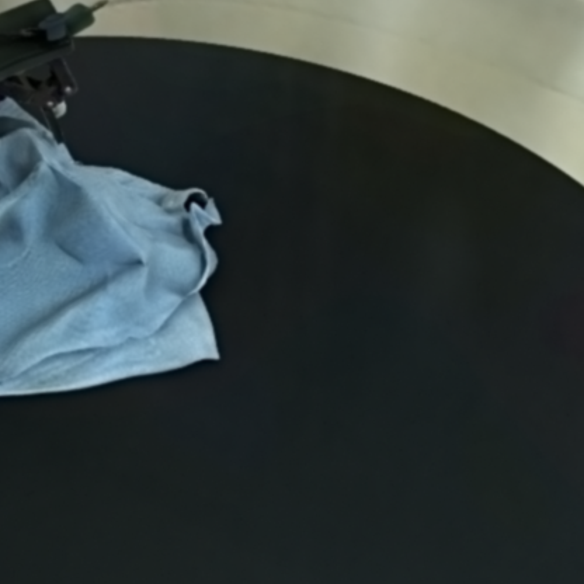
the spot at (435, 367) camera distance - 31.3 inches
deeper object, the spot at (32, 125) vs the light blue cloth seen at (61, 319) - The spot at (32, 125)
true distance the light blue cloth seen at (61, 319) to the spot at (2, 222) - 4.4 inches
3D dist the spot at (187, 354) to the spot at (32, 125) - 10.9 inches
